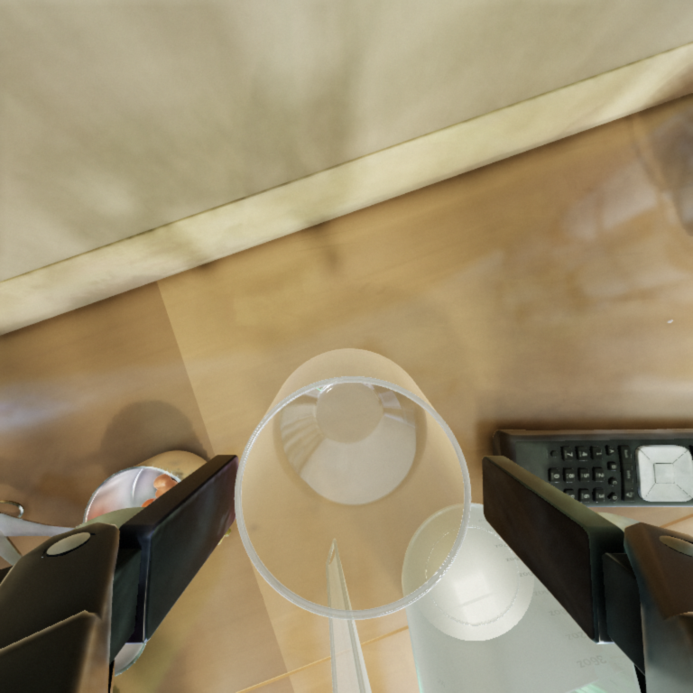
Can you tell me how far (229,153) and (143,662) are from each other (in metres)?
0.339

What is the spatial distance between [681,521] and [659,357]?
122 millimetres

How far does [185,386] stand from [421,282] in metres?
0.198

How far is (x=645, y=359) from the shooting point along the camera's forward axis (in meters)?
0.180

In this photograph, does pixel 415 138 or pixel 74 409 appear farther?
pixel 74 409

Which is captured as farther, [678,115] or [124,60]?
[678,115]

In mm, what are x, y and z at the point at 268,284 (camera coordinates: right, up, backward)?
(-61, 48, -183)

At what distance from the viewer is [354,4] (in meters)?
0.080

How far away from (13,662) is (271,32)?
0.482 feet

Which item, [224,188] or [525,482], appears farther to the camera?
[224,188]

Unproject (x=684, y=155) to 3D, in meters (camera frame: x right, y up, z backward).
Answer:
(0.269, 0.152, -0.187)

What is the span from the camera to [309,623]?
172mm

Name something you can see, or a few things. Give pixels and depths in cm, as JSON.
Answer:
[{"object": "clear drinking glass", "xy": [311, 473], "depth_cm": 15.0}]

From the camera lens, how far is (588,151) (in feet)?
0.615

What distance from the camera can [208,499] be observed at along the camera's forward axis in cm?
6.4

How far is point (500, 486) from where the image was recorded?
72mm

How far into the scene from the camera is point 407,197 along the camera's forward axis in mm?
186

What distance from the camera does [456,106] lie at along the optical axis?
129mm
